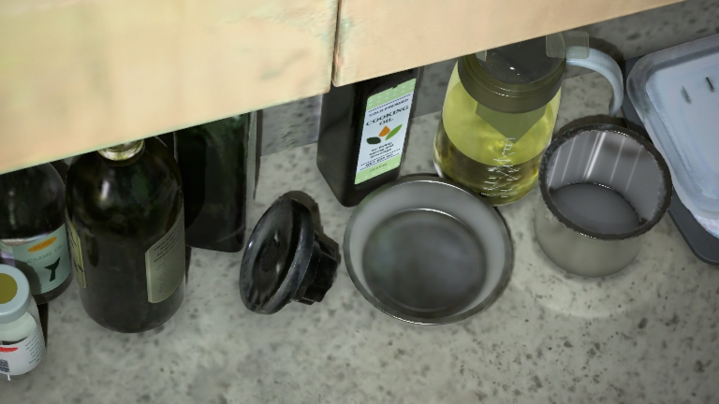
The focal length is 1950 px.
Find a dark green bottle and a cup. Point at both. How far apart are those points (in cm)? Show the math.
Dark green bottle: pixel (130, 215), depth ≈ 135.6 cm
Cup: pixel (606, 188), depth ≈ 160.8 cm
Offset across the image ≈ 36.2 cm
Depth offset = 160.8 − 135.6 = 25.2 cm
Straight-line distance = √(offset across the image² + depth offset²) = √(36.2² + 25.2²) = 44.1 cm
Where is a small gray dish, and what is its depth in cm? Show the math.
Pixel: (422, 235)
Edge pixels: (343, 250), (510, 250)
Size in the image = 510 − 343 = 167 px
Physical size ≈ 13.2 cm
Depth = focal length × physical size ÷ size in the image = 1950 × 13.2 ÷ 167 = 154.1 cm
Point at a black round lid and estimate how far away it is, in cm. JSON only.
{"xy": [271, 276], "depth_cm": 149.6}
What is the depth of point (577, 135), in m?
1.540
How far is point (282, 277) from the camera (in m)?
1.481
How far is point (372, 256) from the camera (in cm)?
156.3
